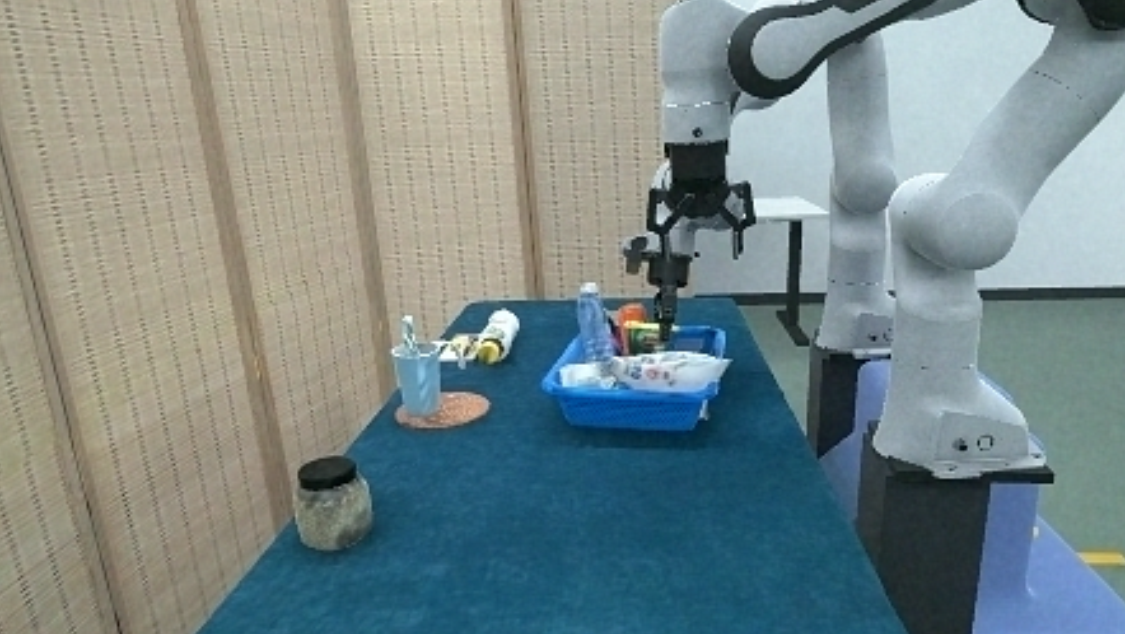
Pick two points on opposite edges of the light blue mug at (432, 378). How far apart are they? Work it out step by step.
True size ≈ 11.6 cm
Edge pixels: (424, 343), (440, 409)
Size in pixels = √((440 − 424)² + (409 − 343)²) = 68 px
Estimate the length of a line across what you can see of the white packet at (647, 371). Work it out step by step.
True size ≈ 18.4 cm
Edge pixels: (605, 371), (725, 371)
Size in pixels = 725 − 605 = 120 px
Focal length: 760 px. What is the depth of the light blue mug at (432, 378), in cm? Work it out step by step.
Depth = focal length × true size / size in pixels = 760 × 11.6 / 68 = 129.6 cm
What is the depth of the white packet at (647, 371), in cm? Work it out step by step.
Depth = focal length × true size / size in pixels = 760 × 18.4 / 120 = 116.5 cm
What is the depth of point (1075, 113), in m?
0.91
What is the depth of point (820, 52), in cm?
85.8
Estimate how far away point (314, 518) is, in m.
0.88
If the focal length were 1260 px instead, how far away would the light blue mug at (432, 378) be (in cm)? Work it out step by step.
Depth = focal length × true size / size in pixels = 1260 × 11.6 / 68 = 214.9 cm
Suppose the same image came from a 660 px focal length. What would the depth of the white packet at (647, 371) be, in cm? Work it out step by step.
Depth = focal length × true size / size in pixels = 660 × 18.4 / 120 = 101.2 cm
